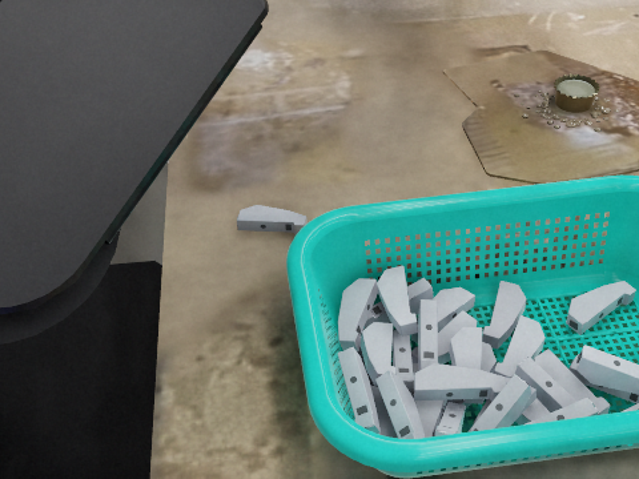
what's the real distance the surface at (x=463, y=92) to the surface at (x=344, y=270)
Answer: Approx. 9.0 inches
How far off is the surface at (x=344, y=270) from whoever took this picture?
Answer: Approx. 18.0 inches
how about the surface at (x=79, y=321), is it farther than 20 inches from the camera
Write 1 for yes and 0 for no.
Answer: 1
